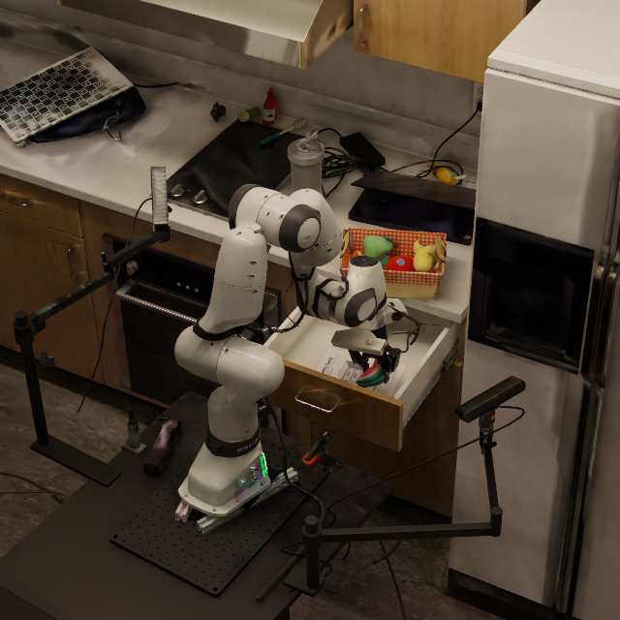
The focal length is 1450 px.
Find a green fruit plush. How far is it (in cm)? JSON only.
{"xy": [371, 250], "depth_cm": 372.8}
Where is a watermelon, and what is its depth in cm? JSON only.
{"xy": [364, 380], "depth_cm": 356.2}
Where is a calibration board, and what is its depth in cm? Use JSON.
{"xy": [23, 99], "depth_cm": 443.7}
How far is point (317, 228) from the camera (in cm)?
304.3
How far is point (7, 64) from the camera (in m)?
4.682
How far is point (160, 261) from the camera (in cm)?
410.1
